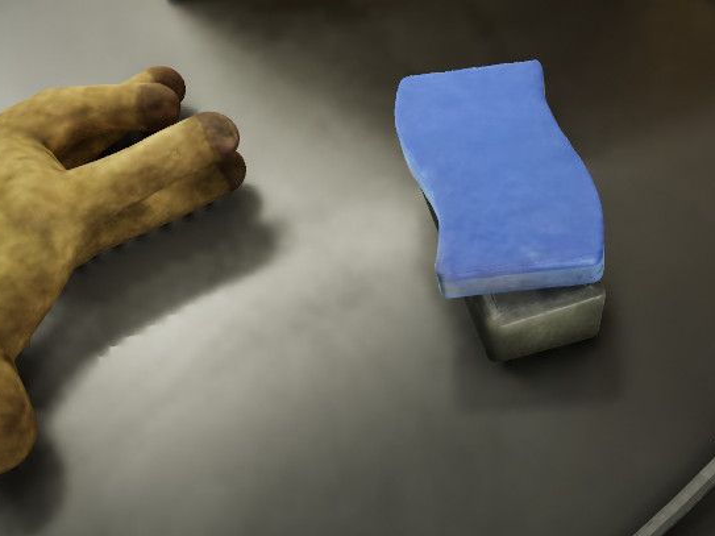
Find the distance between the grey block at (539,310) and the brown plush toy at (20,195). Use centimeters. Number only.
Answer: 22.3
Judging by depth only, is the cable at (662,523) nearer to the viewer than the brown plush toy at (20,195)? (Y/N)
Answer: Y
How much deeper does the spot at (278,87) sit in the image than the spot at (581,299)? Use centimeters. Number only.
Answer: 13.1
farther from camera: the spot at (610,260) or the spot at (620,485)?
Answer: spot at (610,260)
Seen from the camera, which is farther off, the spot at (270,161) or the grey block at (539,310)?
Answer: spot at (270,161)
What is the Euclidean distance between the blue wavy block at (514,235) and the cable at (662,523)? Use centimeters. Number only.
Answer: 12.1
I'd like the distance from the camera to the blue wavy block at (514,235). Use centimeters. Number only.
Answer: 35.8
